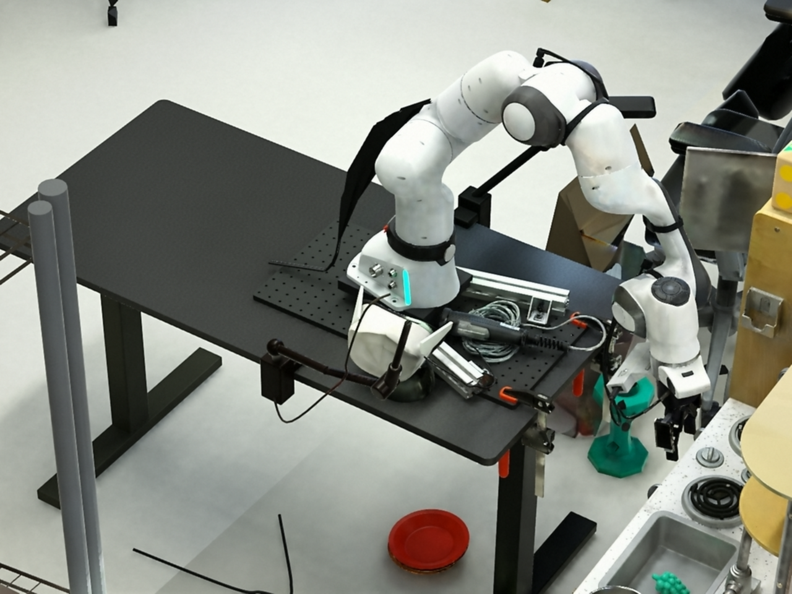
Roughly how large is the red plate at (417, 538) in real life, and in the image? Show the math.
Physical size ≈ 17.5 cm
Edges: (388, 539), (469, 539)
Size in pixels = 469 − 388 = 81 px
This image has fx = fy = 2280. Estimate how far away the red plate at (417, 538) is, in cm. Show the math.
Depth = focal length × physical size / size in pixels = 2280 × 17.5 / 81 = 492.6 cm
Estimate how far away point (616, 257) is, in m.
5.06
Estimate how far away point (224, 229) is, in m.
4.66
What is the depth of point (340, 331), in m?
4.39
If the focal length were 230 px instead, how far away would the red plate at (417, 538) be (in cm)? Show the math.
Depth = focal length × physical size / size in pixels = 230 × 17.5 / 81 = 49.7 cm
